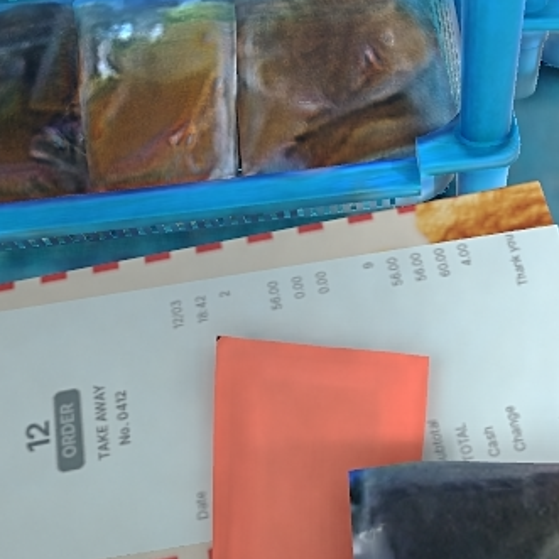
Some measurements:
the spot at <497, 475>–the snack box seen at <75, 455> distance (centimetres) = 12
3D dist the spot at <37, 529> to the spot at <108, 58> (centimetres) = 23
depth reading for the spot at <37, 529> (centimetres) = 27
the snack box seen at <75, 455> z distance from camera (centimetres) = 28
